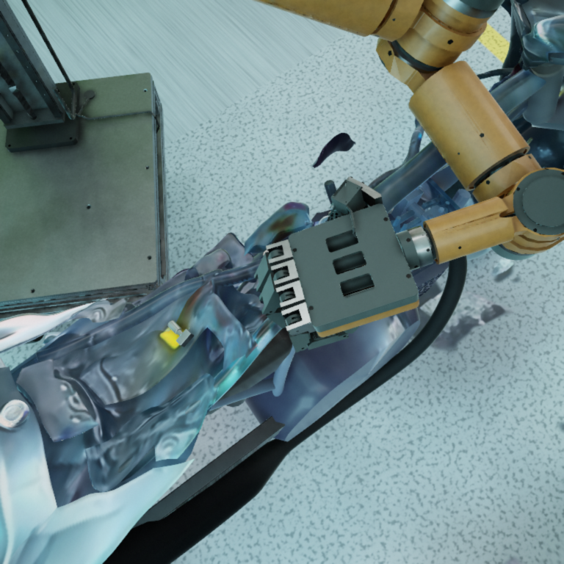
Of the spot at (158, 426) and the spot at (375, 315), which lies nearer to the camera? Answer: the spot at (375, 315)
Please tell me the depth of the spot at (241, 371) as seen from the camera. Answer: 71.5 centimeters
Guess how far the spot at (80, 259) is from the lens. Answer: 114.0 centimeters
